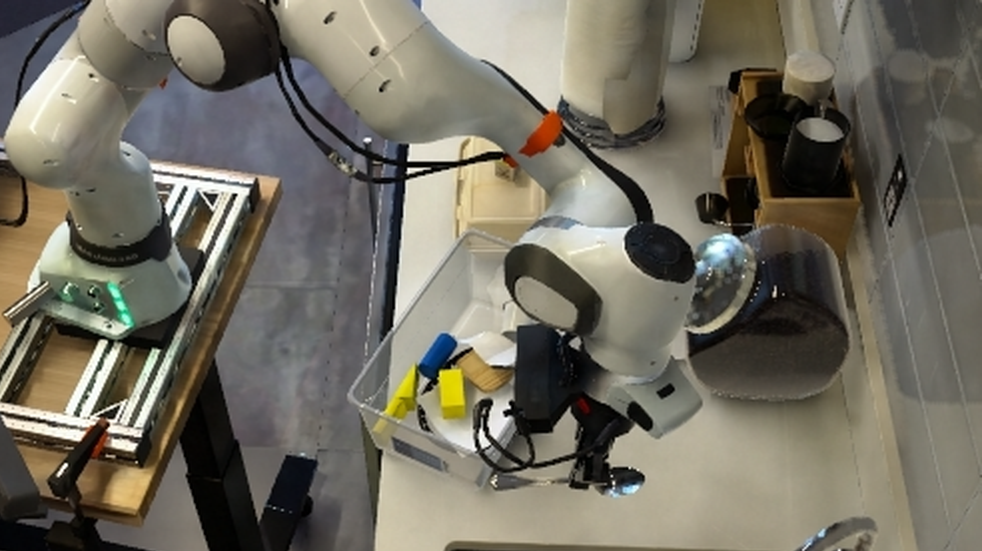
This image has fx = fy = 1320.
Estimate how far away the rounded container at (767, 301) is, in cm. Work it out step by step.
Actual size ≈ 22.1 cm
Opposite edges: (767, 226), (767, 398)
Size in the image = 398 − 226 = 172 px
Distance = focal length × actual size ÷ size in the image = 1320 × 22.1 ÷ 172 = 169.6 cm
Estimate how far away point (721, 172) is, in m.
1.954
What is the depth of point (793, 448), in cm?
165.4
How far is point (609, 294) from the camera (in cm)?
121.4
